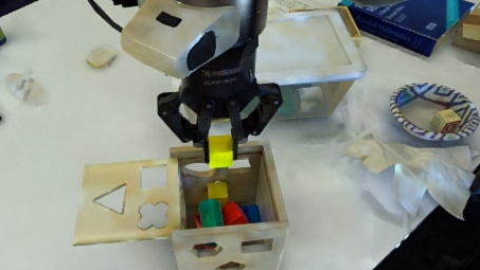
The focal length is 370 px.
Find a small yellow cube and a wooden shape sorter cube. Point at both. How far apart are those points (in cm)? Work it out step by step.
Small yellow cube: at (218, 143), depth ≈ 46.8 cm
Wooden shape sorter cube: at (264, 252), depth ≈ 47.7 cm
Difference in the image plane ≈ 15.1 cm
Depth difference = 47.7 - 46.8 = 0.9 cm
Distance = √(difference in the image plane² + depth difference²) = √(15.1² + 0.9²) = 15.1 cm
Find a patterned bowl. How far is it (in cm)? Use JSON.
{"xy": [410, 99], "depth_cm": 73.1}
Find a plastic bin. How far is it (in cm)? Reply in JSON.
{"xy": [305, 97], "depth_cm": 67.9}
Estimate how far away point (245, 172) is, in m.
0.56
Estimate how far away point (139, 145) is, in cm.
71.6
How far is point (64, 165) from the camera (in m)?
0.70
